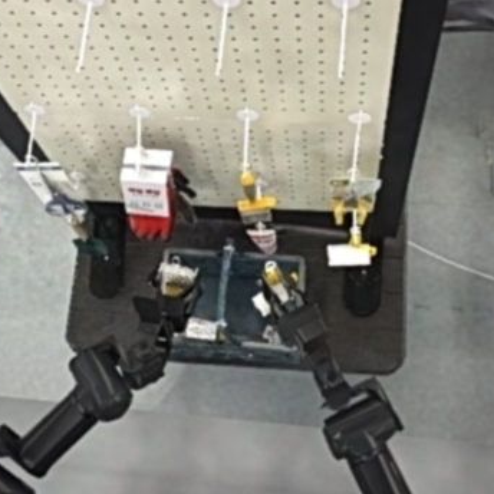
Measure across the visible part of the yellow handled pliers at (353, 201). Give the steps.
Actual size ≈ 7.1 cm
Opposite edges: (330, 201), (373, 201)
Apparent size = 373 − 330 = 43 px
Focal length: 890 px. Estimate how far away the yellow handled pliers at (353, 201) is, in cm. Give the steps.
Depth = focal length × actual size / apparent size = 890 × 7.1 / 43 = 147.0 cm
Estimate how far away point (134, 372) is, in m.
1.577
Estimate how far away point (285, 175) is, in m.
1.623
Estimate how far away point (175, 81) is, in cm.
132.1
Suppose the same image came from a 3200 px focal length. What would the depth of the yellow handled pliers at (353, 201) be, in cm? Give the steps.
Depth = focal length × actual size / apparent size = 3200 × 7.1 / 43 = 528.4 cm
